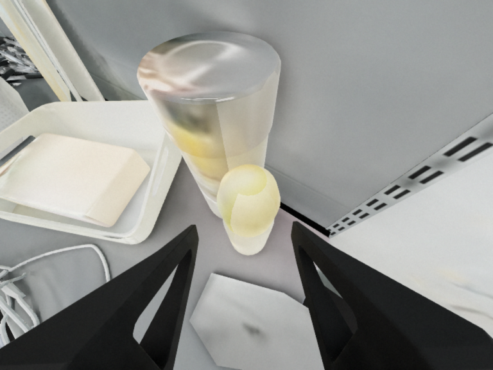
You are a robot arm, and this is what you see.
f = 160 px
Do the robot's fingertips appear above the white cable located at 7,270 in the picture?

yes

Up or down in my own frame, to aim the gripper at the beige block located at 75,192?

down

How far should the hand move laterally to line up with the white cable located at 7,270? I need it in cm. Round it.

left: 29 centimeters

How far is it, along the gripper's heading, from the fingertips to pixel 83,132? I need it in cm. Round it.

24 centimeters

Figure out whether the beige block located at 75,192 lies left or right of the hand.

left

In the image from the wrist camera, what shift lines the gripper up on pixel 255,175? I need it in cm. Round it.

right: 1 centimeter / up: 4 centimeters

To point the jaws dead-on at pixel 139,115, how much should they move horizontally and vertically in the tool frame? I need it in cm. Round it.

left: 16 centimeters / up: 5 centimeters

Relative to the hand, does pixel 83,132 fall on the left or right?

left

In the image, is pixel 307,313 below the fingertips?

yes

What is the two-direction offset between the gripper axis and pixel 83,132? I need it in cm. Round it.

left: 30 centimeters / up: 2 centimeters

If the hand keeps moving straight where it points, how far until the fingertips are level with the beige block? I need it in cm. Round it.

10 centimeters

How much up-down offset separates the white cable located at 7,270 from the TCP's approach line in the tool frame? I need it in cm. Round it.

down: 11 centimeters

